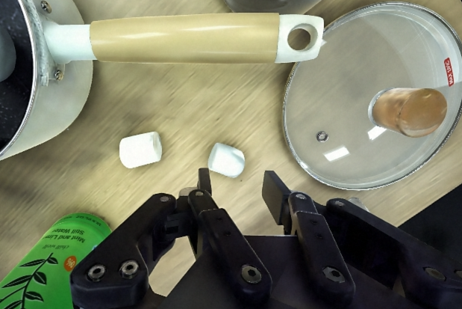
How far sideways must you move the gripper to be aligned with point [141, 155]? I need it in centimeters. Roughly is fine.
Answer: The off-center distance of point [141, 155] from the gripper centerline is 8 cm left.
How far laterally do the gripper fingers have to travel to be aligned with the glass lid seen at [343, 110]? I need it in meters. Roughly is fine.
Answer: The lateral offset of the glass lid seen at [343, 110] from the gripper fingertips is 0.10 m right.
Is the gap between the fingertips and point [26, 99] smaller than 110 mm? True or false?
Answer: false
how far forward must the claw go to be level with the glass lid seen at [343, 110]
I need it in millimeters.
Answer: Only counting the approach direction, the glass lid seen at [343, 110] is forward of the fingertip plane by 34 mm.
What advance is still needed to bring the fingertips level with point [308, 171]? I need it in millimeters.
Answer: The approach depth from the fingertips to point [308, 171] is about 46 mm.
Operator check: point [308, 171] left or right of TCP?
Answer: Relative to the gripper, point [308, 171] is on the right.
